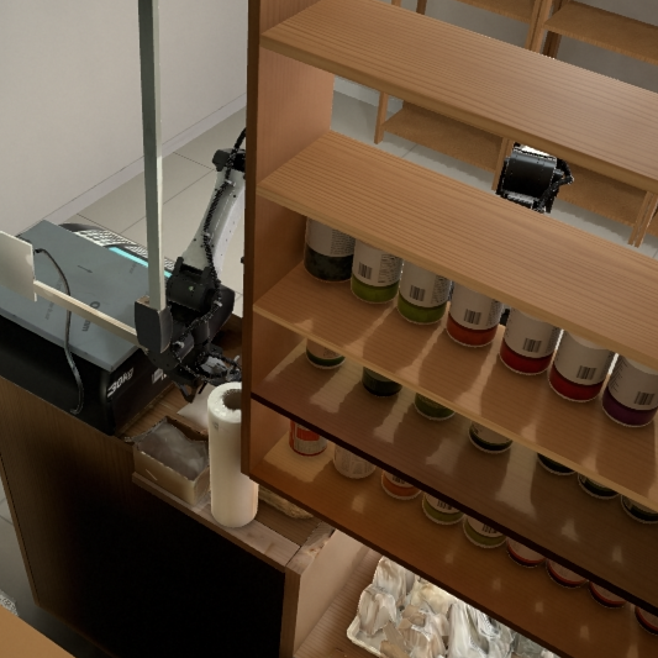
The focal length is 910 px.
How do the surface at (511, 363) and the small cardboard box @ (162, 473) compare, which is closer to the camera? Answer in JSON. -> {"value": "surface at (511, 363)"}
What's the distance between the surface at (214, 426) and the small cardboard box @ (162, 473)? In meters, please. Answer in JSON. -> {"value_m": 0.24}
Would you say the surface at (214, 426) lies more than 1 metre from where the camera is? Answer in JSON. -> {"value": true}
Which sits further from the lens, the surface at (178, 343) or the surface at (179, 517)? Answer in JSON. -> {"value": "surface at (179, 517)"}
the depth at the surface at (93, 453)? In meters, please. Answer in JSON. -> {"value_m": 1.82}
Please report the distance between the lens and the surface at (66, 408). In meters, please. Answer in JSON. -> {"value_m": 1.72}
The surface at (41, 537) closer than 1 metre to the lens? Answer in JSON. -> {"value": false}
